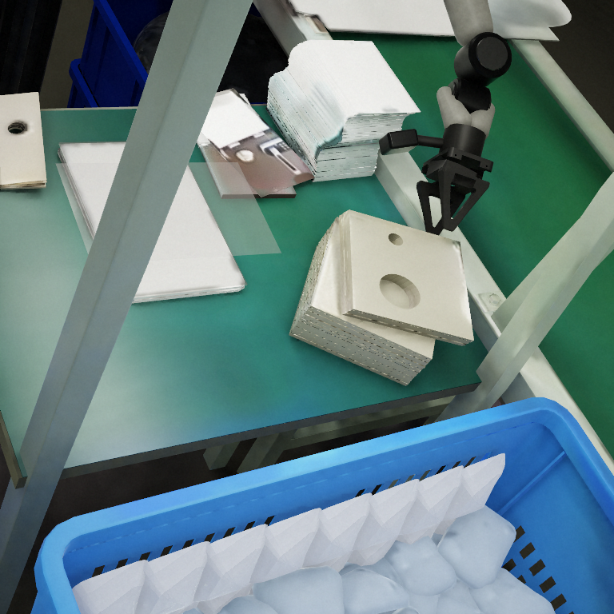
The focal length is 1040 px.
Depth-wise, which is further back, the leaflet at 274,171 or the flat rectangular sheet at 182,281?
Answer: leaflet
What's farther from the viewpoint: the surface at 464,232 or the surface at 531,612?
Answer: surface at 464,232
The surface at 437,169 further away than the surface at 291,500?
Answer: Yes.
